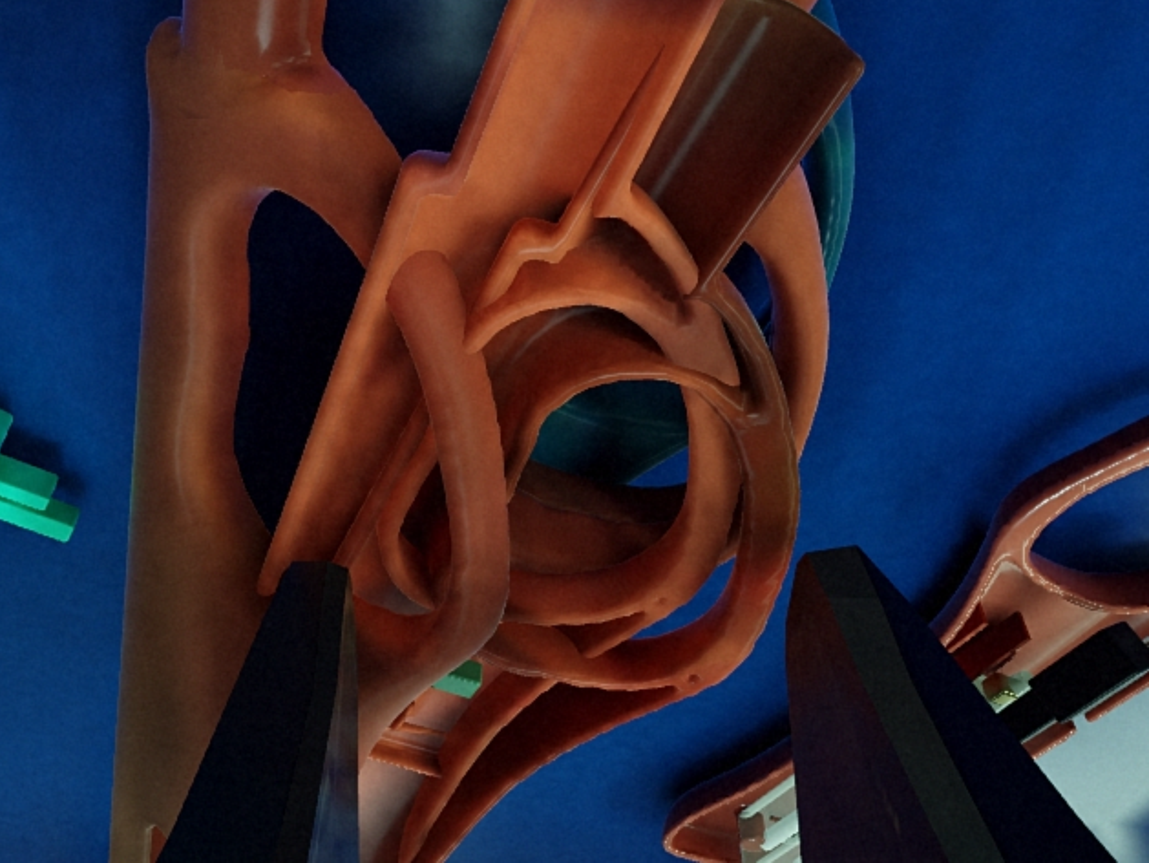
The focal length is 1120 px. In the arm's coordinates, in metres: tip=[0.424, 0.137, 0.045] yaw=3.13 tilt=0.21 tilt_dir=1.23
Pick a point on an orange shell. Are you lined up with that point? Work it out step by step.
Orange shell: at (658, 498)
Where the gripper would land: (571, 418)
Gap right in the picture ≈ 0.009 m
Gap up in the picture ≈ -0.007 m
Picture right, in the arm's axes = (cos(yaw), sin(yaw)) = (cos(3.13), sin(3.13)) = (-1.000, 0.012)
Picture up, in the arm's axes = (-sin(yaw), cos(yaw)) = (-0.012, -1.000)
Move = gap right * picture right + gap up * picture up = 0.009 * (-1.000, 0.012) + (-0.007) * (-0.012, -1.000) = (-0.009, 0.007) m
Target = tip + move = (0.424, 0.137) + (-0.009, 0.007) = (0.415, 0.144) m
Distance to move = sqrt((-0.009)^2 + 0.007^2) = 0.011 m
Lined up (within 0.02 m)? 0.011 < 0.02, so yes
